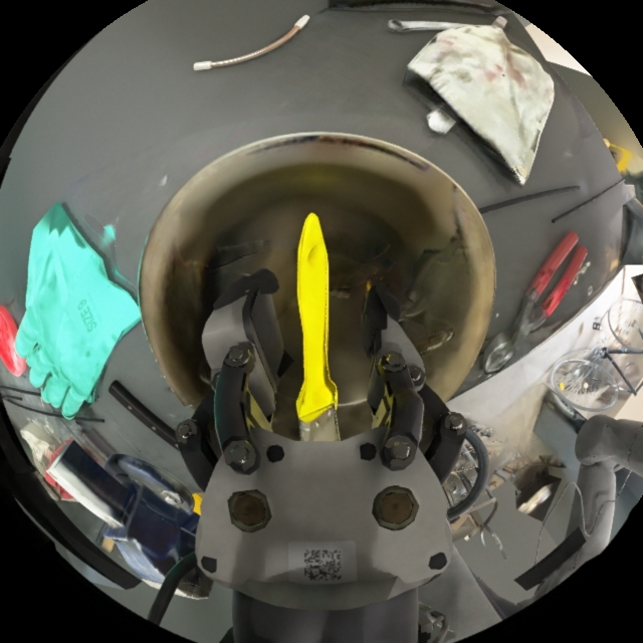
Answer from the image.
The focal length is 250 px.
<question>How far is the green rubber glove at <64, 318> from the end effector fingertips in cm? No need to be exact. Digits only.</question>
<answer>24</answer>
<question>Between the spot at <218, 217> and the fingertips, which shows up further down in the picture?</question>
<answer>The fingertips.</answer>
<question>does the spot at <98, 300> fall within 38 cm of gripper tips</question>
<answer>Yes.</answer>
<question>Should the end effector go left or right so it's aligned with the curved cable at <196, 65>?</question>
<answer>left</answer>
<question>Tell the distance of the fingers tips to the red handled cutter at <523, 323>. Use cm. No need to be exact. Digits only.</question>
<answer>20</answer>
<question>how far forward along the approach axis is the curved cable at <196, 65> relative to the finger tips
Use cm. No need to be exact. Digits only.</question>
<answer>11</answer>
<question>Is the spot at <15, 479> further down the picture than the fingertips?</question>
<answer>Yes.</answer>
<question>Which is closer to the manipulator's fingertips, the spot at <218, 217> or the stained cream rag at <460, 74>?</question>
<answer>spot at <218, 217></answer>
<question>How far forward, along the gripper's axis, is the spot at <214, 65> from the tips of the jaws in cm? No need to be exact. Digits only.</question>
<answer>11</answer>
